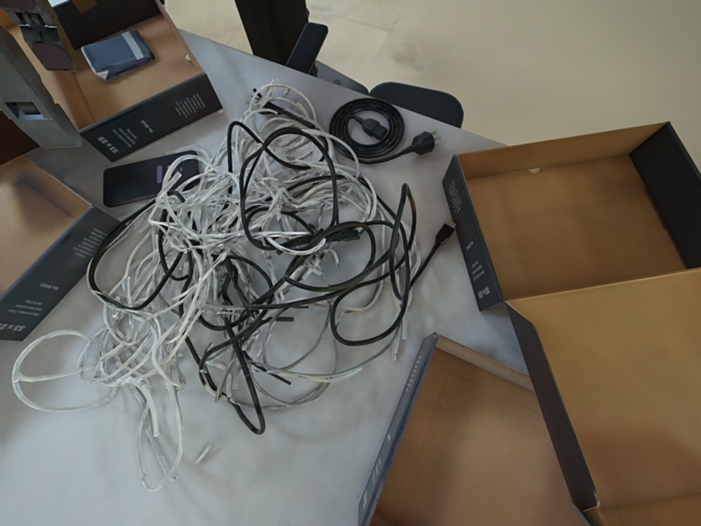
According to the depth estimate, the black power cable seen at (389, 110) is 606 mm from the camera.
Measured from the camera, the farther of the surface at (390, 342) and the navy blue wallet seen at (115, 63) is the navy blue wallet seen at (115, 63).
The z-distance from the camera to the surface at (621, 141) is 518 mm.
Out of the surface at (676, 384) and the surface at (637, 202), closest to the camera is the surface at (676, 384).
